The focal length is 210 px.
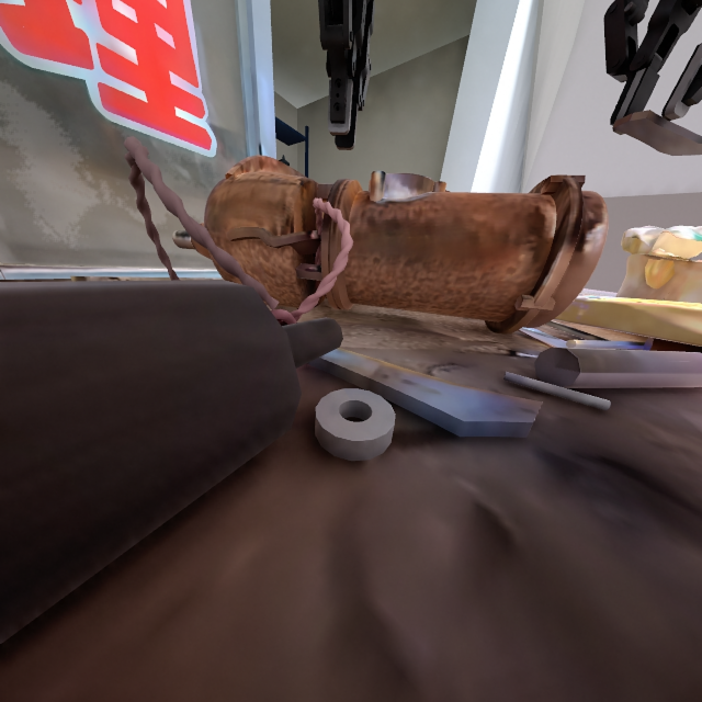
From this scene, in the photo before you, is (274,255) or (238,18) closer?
(274,255)

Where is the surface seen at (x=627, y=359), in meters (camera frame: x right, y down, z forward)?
(0.170, 0.005, 0.130)

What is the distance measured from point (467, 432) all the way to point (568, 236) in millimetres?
189

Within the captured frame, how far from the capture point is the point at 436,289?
0.721 feet

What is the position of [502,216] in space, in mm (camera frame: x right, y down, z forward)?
(135, -120, 188)

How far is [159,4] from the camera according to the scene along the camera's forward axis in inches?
17.37

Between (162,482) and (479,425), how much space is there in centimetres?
10.5

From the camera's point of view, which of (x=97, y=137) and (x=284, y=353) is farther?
(x=97, y=137)

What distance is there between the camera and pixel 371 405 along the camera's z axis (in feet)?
0.30

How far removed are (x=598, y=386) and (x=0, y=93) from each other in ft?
2.88

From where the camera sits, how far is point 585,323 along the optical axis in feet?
0.85

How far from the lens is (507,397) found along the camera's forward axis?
0.11 metres

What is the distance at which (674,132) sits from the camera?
0.19m

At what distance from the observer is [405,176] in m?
0.21

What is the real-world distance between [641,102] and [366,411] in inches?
14.52

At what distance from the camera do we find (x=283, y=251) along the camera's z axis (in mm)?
220

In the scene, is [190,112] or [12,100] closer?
[12,100]
